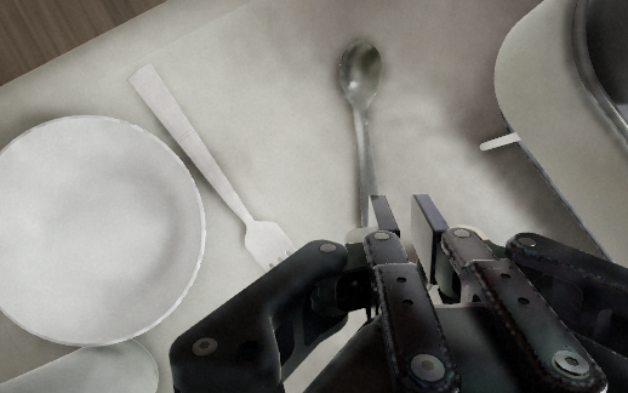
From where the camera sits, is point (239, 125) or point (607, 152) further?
point (239, 125)

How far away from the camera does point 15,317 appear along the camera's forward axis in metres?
0.24

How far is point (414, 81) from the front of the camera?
267mm

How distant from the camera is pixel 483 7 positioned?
0.27 meters

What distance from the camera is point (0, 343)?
0.898ft

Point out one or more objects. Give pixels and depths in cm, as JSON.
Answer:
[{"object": "spoon", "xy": [364, 63], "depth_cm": 26.3}, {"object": "fork", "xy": [159, 98], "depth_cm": 26.4}, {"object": "small white bowl", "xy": [60, 198], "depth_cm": 26.5}]

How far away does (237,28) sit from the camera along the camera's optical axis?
0.27 m

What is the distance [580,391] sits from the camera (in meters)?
0.07

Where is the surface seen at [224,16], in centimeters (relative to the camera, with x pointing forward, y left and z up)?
(26.6, 6.0, 12.2)

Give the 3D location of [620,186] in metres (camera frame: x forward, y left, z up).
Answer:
(0.166, -0.134, 0.005)

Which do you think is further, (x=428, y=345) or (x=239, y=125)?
(x=239, y=125)

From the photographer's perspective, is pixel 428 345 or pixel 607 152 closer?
pixel 428 345

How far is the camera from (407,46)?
10.49 inches

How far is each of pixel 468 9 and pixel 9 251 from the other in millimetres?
337

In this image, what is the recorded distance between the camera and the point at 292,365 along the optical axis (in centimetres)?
10.9

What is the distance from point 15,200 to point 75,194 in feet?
0.10

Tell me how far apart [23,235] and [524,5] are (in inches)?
14.38

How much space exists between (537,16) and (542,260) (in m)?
0.13
